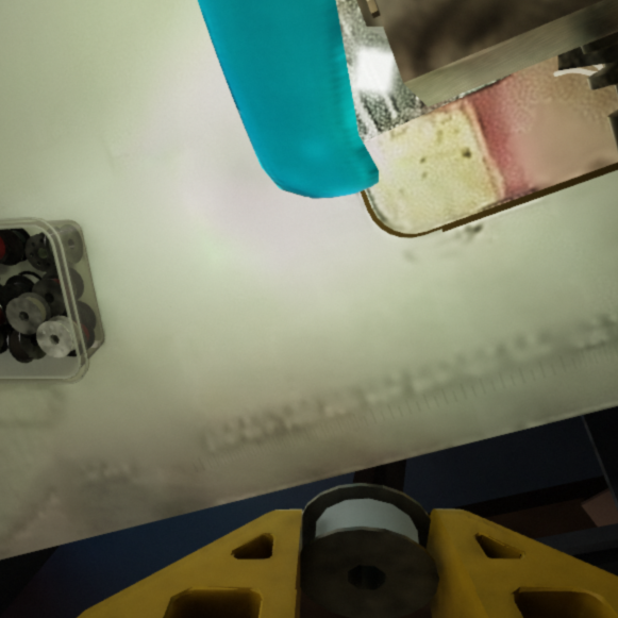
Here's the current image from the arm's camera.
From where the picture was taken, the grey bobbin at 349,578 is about 3.9in away.
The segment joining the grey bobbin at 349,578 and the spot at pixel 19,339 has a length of 11.5in.
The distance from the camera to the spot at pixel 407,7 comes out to 3.7in.
